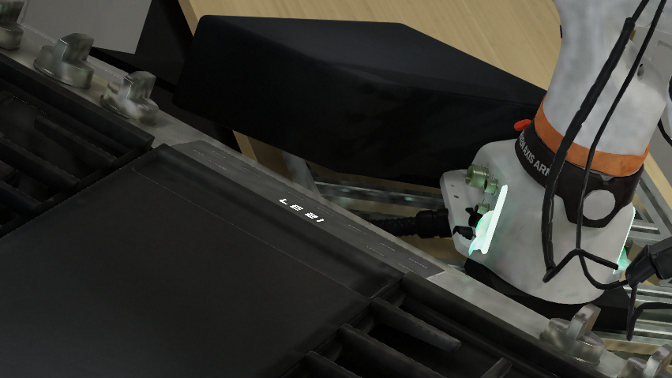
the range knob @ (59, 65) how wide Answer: Just about 0.05 metres.
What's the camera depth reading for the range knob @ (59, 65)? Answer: The camera is 2.31 metres from the range knob @ (59, 65).
